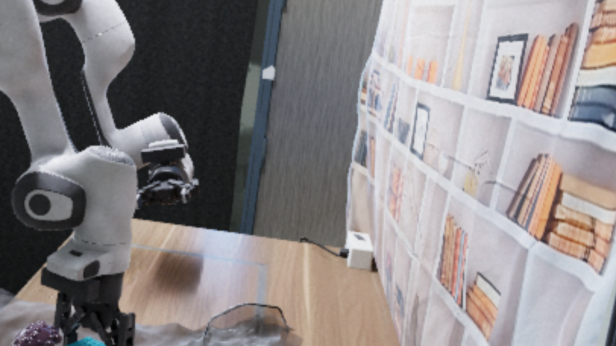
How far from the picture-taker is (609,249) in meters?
0.840

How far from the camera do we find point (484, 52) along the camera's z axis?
1287mm

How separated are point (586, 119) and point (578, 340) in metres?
0.231

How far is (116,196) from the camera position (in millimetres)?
1200

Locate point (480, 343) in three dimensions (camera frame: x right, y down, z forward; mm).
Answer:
(224, 223, 1140)

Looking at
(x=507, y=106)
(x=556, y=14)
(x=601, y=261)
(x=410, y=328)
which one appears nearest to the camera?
(x=601, y=261)

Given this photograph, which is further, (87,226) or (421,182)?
(421,182)

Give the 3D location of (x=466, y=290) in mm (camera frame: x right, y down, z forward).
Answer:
(224, 166, 1229)

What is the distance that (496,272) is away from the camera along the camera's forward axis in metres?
1.132

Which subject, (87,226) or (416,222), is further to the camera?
(416,222)

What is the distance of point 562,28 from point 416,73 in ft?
2.214

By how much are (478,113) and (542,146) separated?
252mm

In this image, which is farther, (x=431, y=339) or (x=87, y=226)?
(x=431, y=339)

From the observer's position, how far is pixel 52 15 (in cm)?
166.6

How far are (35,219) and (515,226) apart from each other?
25.87 inches

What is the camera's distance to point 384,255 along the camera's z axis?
188.8cm

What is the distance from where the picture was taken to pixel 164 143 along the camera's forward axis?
1760mm

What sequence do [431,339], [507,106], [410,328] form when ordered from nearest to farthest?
[507,106] → [431,339] → [410,328]

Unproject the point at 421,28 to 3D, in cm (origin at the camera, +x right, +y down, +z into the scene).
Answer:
(22.5, -29.1, 168.9)

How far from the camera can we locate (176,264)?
1879mm

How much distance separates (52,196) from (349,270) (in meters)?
0.985

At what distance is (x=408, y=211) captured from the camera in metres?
1.620

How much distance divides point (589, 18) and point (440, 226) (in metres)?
0.524
